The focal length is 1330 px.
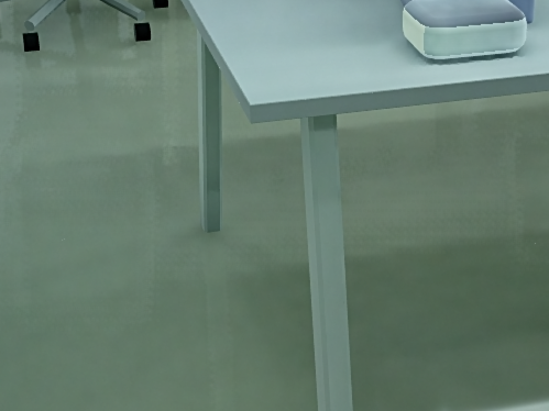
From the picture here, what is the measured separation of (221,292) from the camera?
264.8 cm

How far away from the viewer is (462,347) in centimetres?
244.0

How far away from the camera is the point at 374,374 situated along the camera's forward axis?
93.39 inches

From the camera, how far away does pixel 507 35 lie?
67.00 inches

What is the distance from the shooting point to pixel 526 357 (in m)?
2.404

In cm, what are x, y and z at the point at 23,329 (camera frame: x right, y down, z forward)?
(-47.2, 23.2, 254.7)

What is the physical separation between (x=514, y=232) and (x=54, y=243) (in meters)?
0.984

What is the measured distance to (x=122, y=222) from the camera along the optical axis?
9.642 ft

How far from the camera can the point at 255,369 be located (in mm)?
2397

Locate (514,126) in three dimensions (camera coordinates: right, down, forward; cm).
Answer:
(61.4, -20.1, 337.0)

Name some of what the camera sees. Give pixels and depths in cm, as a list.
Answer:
- small rounded block [489,15]: 169.8 cm

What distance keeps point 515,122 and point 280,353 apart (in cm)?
123.1

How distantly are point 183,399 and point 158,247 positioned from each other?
569 millimetres

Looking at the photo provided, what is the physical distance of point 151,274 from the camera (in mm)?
2725

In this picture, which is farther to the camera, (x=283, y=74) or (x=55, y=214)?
(x=55, y=214)

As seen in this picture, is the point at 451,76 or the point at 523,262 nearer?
the point at 451,76

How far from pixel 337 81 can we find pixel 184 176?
5.018 ft

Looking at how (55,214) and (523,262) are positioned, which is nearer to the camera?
(523,262)
